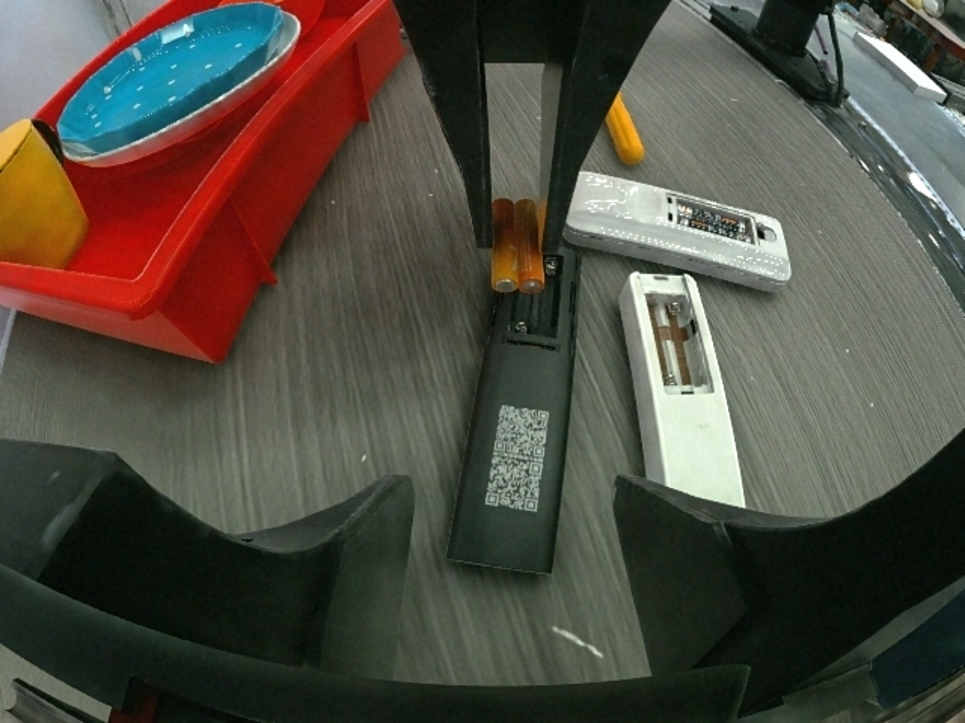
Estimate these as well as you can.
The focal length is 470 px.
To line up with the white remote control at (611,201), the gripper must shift right.
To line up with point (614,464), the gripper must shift right.
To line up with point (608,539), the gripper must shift right.
